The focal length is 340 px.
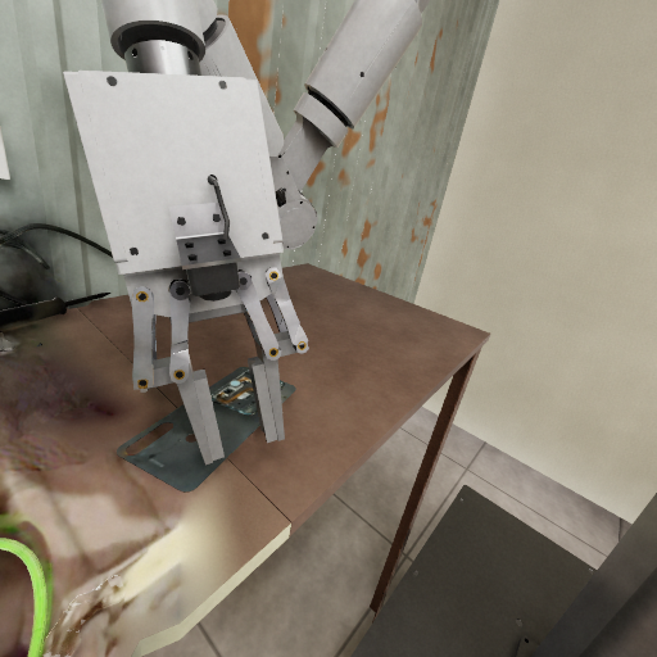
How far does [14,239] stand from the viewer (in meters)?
0.37

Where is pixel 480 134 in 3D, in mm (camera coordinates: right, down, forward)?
(658, -841, 1490)

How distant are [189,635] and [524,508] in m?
1.26

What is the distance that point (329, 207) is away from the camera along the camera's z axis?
88.8 centimetres

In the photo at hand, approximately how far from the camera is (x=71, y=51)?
0.36 m

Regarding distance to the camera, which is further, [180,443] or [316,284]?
[316,284]

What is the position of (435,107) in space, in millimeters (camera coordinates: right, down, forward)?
(382, -789, 1227)

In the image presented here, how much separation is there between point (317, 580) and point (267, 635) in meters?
0.19

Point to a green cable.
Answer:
[37,626]

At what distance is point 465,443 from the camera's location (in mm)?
1719

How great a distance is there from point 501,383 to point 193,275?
175.4 centimetres

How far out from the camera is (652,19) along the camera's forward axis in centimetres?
110.9

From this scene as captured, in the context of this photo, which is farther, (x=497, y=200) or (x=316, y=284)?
(x=497, y=200)

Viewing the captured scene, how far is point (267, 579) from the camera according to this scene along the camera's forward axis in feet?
3.29

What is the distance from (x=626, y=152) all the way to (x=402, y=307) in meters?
1.20

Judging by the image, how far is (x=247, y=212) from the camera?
0.644ft

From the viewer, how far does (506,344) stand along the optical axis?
1597 mm

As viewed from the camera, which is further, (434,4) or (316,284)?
(434,4)
